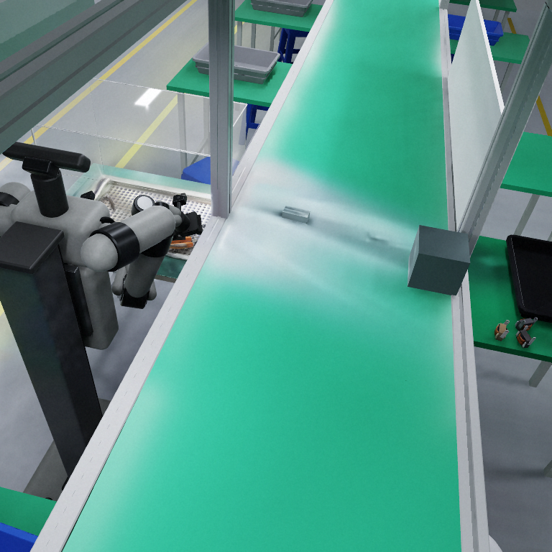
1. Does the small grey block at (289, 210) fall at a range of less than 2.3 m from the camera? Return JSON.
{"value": true}
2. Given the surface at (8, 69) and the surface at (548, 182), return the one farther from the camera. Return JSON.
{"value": "surface at (548, 182)"}
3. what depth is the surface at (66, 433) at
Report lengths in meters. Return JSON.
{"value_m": 1.45}
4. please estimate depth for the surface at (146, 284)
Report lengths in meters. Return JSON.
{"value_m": 1.37}
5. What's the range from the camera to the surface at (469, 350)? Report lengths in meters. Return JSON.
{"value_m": 1.02}
